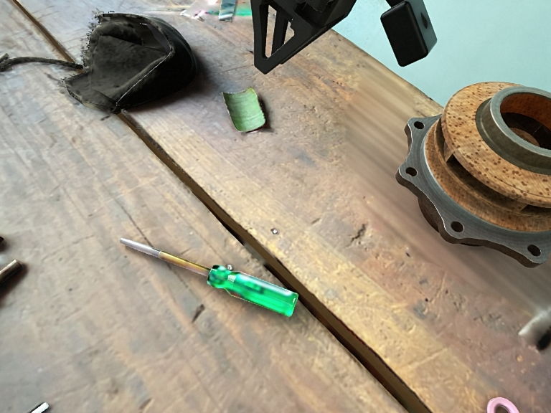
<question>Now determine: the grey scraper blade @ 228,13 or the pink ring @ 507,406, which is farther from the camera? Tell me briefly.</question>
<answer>The grey scraper blade sits farther back.</answer>
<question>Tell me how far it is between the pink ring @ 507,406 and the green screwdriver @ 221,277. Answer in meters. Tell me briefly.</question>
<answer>That's roughly 0.268 m.</answer>
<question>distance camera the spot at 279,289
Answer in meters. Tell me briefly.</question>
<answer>Roughly 0.334 m.</answer>
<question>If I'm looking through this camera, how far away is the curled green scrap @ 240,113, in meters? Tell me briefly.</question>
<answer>0.476 m.</answer>
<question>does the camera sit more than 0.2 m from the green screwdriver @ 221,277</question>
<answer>Yes.</answer>
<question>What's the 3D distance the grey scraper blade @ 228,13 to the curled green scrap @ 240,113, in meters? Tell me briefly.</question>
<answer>Somewhere around 0.221 m.</answer>
